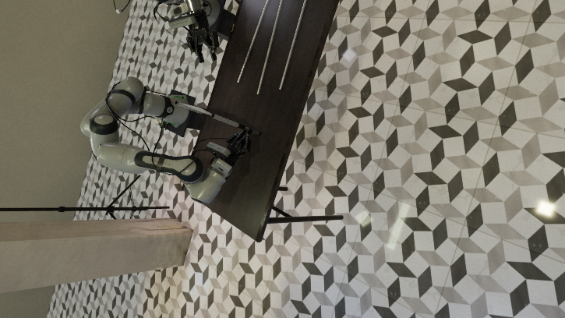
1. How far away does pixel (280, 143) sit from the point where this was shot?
roughly 1.50 m
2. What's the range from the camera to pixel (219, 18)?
roughly 1.85 m
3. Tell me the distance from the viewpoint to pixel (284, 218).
roughly 1.72 m
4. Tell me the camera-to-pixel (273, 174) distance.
roughly 1.51 m
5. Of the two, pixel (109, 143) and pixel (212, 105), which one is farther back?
pixel (212, 105)
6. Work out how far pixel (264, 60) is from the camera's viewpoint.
roughly 1.61 m
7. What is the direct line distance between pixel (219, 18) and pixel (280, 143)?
roughly 0.83 m
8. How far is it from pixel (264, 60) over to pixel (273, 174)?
roughly 0.53 m
